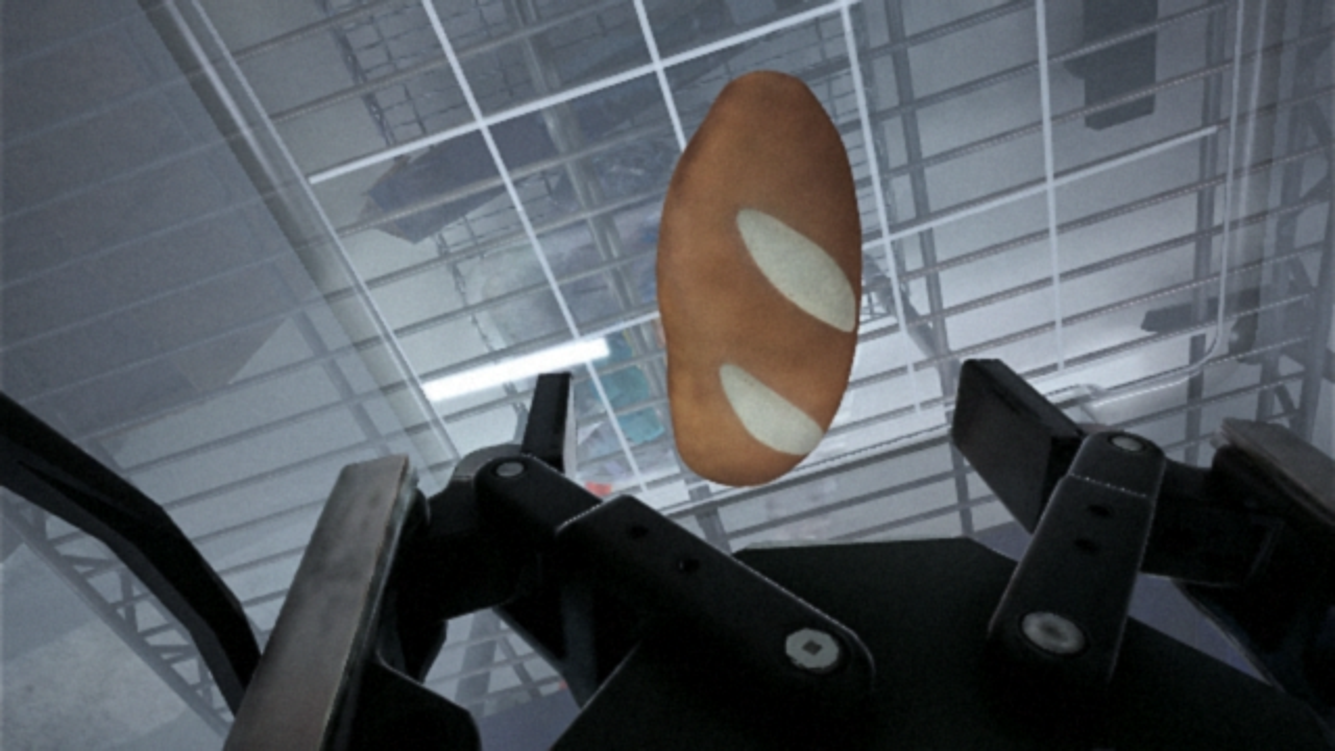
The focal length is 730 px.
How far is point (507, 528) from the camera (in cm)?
10.7
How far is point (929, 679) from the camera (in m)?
0.079
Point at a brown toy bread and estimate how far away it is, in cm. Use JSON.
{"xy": [797, 303], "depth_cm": 21.0}
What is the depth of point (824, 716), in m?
0.071
